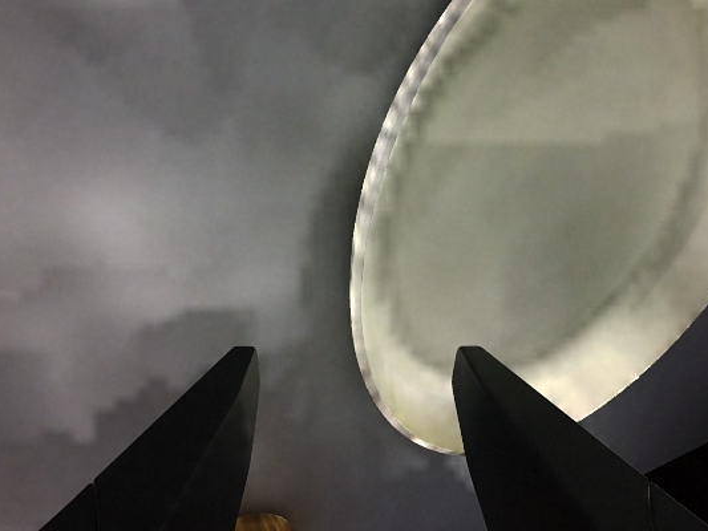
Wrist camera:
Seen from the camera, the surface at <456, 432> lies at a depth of 16.4 cm.
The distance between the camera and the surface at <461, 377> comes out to 7.9 cm.
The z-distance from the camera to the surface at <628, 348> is 20.7 cm.
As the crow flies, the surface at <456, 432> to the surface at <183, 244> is 12.1 cm.
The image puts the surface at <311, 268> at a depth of 12.8 cm.
